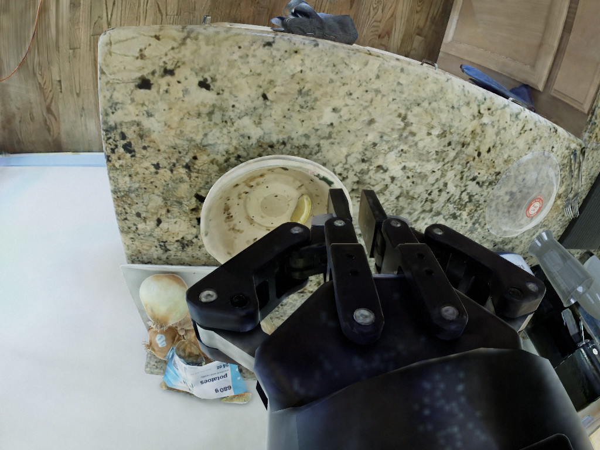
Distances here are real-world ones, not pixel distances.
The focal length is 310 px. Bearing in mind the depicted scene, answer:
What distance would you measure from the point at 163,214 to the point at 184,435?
0.45 meters

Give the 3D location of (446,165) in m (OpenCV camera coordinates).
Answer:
(0.238, -0.097, 0.454)

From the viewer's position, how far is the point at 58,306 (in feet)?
2.11

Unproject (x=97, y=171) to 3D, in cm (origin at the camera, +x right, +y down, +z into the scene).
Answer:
(-91.7, -24.0, 116.6)

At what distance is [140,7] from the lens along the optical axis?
34.74 inches

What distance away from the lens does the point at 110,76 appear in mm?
304

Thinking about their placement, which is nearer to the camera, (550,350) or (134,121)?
(134,121)

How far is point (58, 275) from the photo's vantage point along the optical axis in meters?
0.72

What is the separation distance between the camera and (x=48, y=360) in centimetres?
52.0

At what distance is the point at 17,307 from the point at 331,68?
0.98 m

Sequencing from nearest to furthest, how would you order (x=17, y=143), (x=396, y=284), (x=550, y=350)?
(x=396, y=284) → (x=550, y=350) → (x=17, y=143)

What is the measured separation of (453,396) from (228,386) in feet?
2.09

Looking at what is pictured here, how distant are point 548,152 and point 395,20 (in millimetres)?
930

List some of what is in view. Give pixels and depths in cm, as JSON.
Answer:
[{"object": "yellow lemon slice", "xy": [304, 210], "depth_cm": 44.0}, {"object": "clear plastic lid", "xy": [518, 214], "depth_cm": 49.5}, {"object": "yellow onion", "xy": [162, 296], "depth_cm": 44.9}]

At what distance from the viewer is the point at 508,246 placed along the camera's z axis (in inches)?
24.22

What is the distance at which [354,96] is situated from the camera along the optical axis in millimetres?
370

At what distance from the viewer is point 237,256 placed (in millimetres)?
106

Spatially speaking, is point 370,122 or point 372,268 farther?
point 372,268
